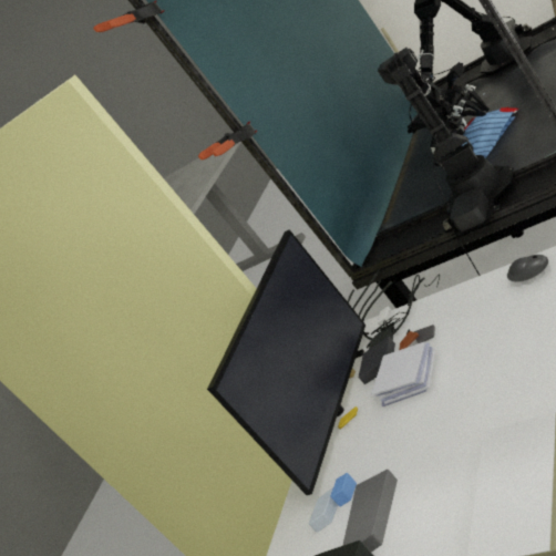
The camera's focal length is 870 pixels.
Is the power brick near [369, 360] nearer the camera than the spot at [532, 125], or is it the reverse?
power brick near [369, 360]

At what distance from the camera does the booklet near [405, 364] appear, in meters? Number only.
2.00

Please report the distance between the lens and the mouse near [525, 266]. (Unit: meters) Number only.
1.97

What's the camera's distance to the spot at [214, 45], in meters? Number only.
2.35

